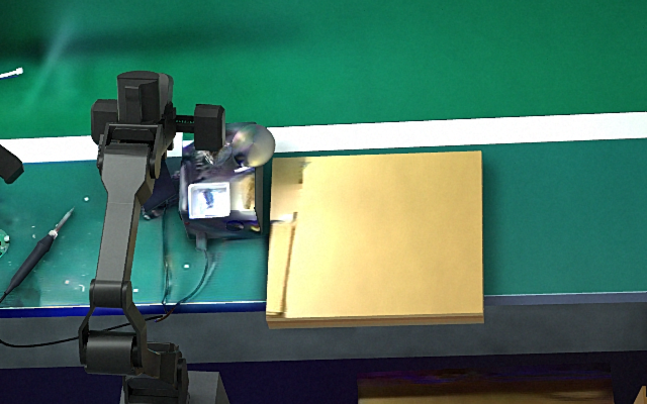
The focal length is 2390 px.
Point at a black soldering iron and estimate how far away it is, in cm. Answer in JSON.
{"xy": [20, 275], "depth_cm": 358.0}
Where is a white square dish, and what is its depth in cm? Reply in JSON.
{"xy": [202, 202], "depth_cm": 352.2}
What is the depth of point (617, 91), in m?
3.647
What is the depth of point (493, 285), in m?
3.501
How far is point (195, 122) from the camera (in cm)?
329.3
